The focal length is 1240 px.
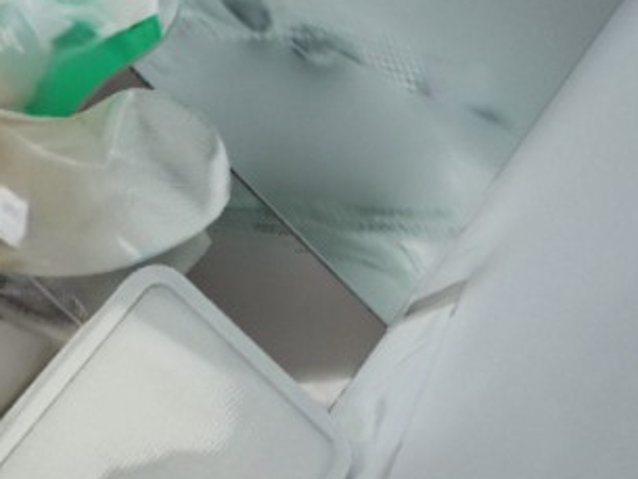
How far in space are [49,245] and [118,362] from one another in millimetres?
129

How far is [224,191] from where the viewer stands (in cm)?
116.5

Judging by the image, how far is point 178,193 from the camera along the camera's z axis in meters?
1.135

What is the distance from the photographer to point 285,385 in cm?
115.2

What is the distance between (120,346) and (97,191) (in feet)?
0.453

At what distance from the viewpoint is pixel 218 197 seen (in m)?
1.161

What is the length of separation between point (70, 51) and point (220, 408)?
1.171ft

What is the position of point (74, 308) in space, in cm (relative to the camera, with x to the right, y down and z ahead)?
(-24.9, 7.0, 124.5)

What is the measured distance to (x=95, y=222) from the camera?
1.098m

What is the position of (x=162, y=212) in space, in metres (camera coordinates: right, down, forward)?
(-0.142, -0.025, 1.115)

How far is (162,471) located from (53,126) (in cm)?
32.6

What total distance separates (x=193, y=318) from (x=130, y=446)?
134 mm

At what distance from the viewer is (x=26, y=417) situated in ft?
3.341

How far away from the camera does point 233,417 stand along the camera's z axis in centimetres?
112.0

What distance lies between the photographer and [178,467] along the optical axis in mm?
1079

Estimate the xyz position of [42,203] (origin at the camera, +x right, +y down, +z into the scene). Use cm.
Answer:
(-24.7, -3.2, 109.4)

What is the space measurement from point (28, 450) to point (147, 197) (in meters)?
0.246

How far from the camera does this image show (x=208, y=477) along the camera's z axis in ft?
3.578
